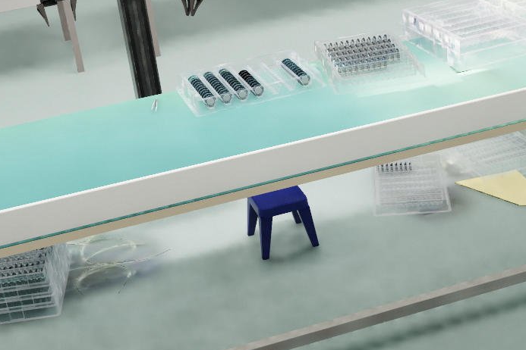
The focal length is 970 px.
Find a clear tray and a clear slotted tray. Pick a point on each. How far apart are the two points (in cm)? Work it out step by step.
Clear tray: at (276, 88), depth ~ 311.3 cm
Clear slotted tray: at (401, 177), depth ~ 402.0 cm
Gap in the image plane ~ 57.2 cm
Depth gap = 402.0 - 311.3 = 90.7 cm
Total distance = sqrt(gap in the image plane**2 + depth gap**2) = sqrt(57.2**2 + 90.7**2) = 107.2 cm
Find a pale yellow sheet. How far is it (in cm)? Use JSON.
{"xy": [514, 185], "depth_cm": 392.9}
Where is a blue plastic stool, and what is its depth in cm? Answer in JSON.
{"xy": [266, 205], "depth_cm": 358.3}
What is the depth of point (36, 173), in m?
2.787
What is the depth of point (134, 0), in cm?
387.2
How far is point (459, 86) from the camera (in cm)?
304.8
